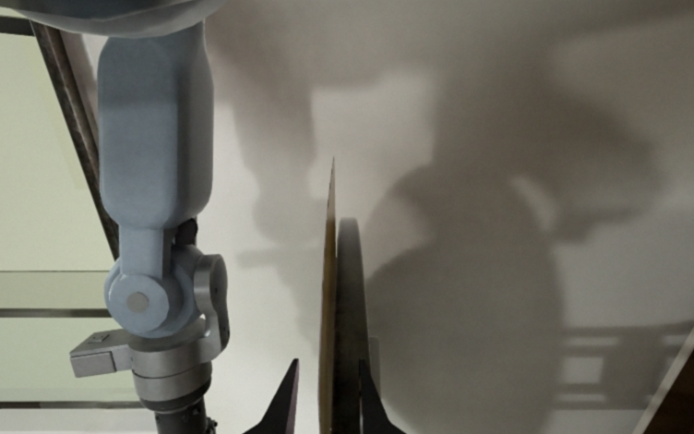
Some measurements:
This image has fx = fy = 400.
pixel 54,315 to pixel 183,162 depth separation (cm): 44.4
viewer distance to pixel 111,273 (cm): 36.1
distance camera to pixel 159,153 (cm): 32.4
